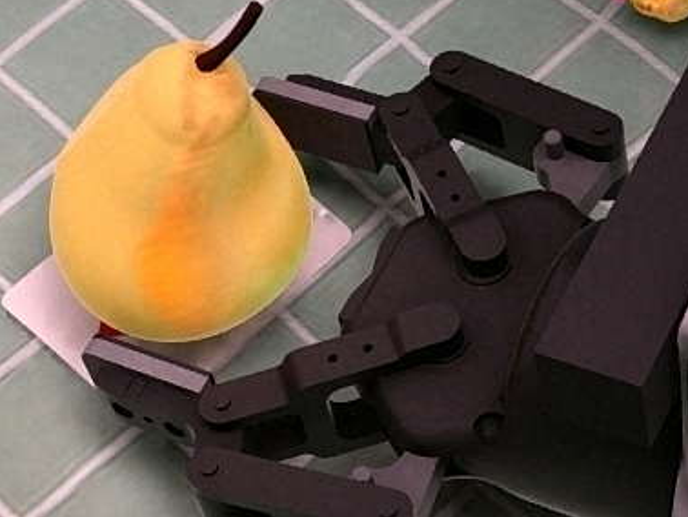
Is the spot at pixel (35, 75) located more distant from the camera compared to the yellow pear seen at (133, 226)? yes
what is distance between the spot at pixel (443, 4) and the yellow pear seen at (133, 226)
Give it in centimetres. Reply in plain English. Taking depth into account, the spot at pixel (443, 4) and the yellow pear seen at (133, 226) are 16.0 centimeters apart.
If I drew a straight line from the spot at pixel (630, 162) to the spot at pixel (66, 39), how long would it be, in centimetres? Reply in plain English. Between the spot at pixel (630, 162) and the spot at pixel (66, 39), the distance is 17.1 centimeters.
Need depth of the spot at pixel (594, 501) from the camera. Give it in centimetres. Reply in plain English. The spot at pixel (594, 501) lies at roughly 54.7 centimeters from the camera.
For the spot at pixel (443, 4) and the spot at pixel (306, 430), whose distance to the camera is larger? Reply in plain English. Of the spot at pixel (443, 4) and the spot at pixel (306, 430), the one with the larger depth is the spot at pixel (443, 4).
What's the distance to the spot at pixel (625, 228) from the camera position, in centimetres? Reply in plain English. The z-distance from the camera to the spot at pixel (625, 228) is 50.1 centimeters.
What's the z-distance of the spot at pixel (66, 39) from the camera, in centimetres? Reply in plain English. Along the camera's viewing axis, the spot at pixel (66, 39) is 68.0 centimeters out.
